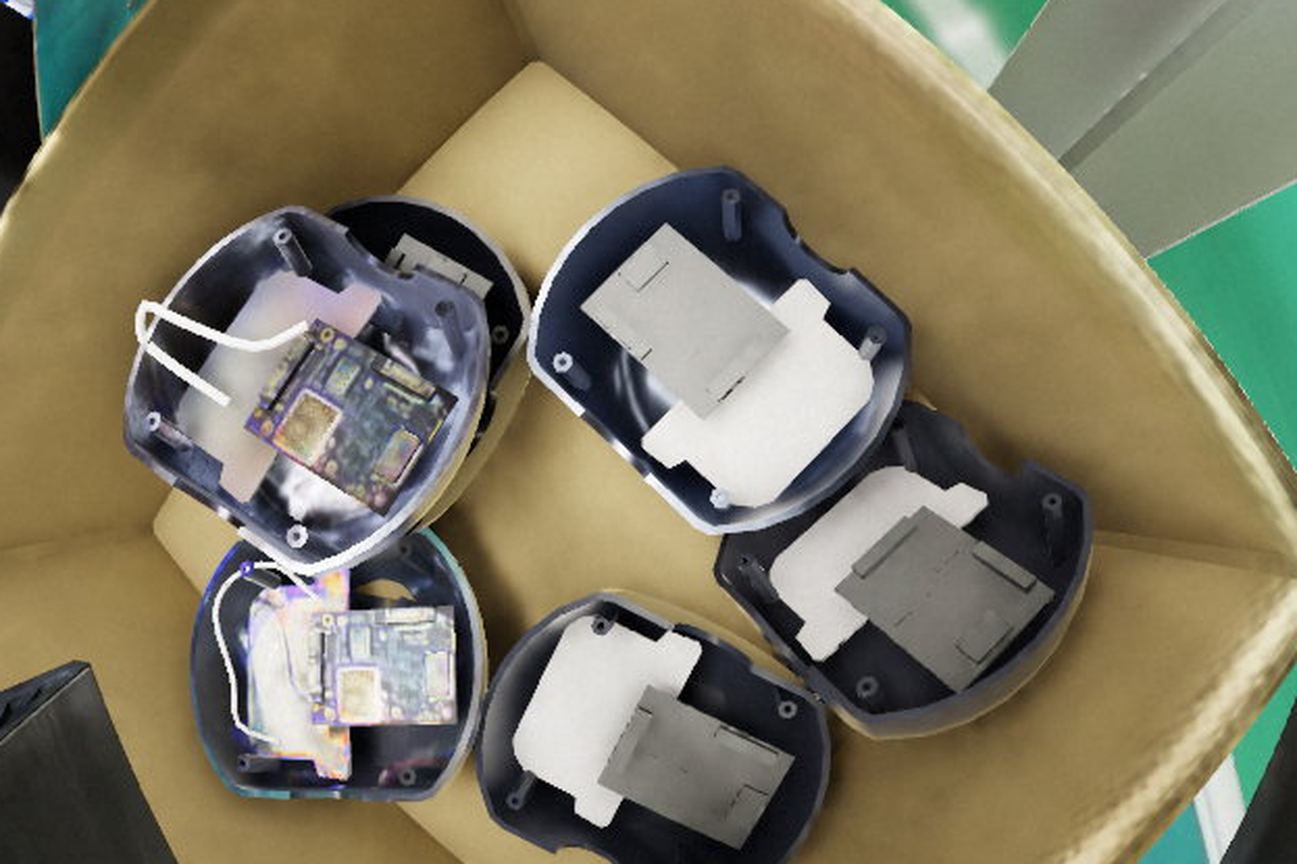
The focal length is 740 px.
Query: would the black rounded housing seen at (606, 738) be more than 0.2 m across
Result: no
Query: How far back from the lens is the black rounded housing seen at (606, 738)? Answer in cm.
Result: 24.2 cm
